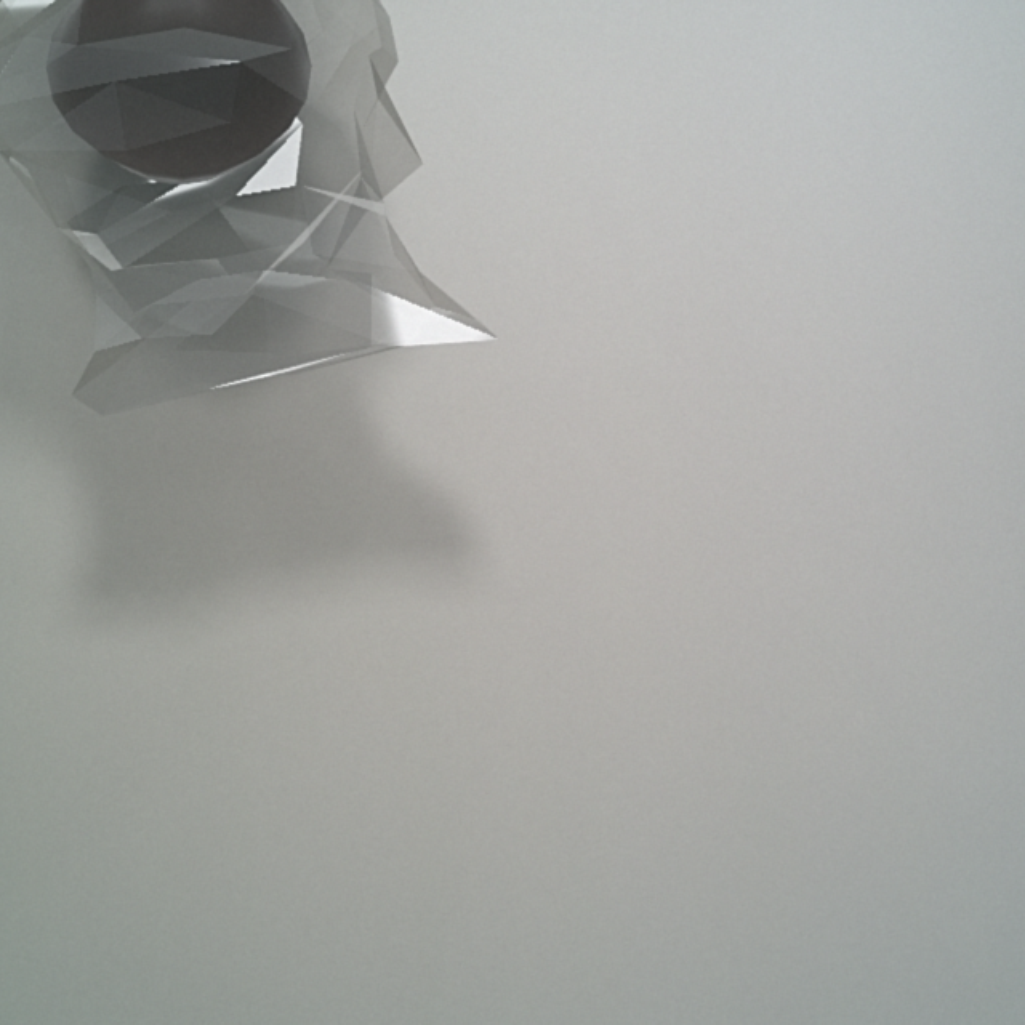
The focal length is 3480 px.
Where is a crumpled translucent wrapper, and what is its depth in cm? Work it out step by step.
Position in the image: (199, 160)
Endpoints: (41, 208), (409, 136)
Size in the image = √((409 − 41)² + (208 − 136)²) = 375 px
True size ≈ 3.5 cm
Distance = focal length × true size / size in the image = 3480 × 3.5 / 375 = 32.5 cm
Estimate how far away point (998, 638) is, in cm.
31.9
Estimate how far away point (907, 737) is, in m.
0.313
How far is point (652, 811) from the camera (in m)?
0.307
